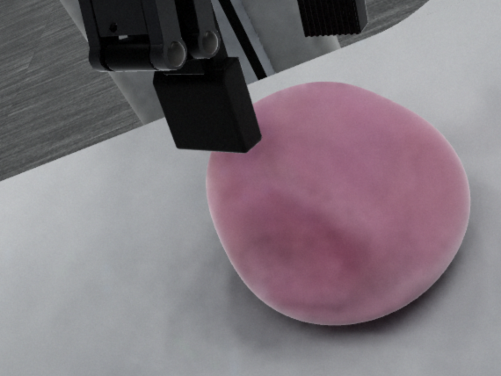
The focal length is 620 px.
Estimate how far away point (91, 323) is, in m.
0.20
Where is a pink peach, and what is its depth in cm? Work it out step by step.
Location: (335, 250)
Endpoints: (255, 295), (414, 112)
Size in the image = √((414 − 255)² + (295 − 112)²) = 242 px
Physical size ≈ 6.4 cm
Depth = focal length × physical size ÷ size in the image = 620 × 6.4 ÷ 242 = 16.4 cm
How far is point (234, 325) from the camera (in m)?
0.17
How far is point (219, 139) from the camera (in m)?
0.13
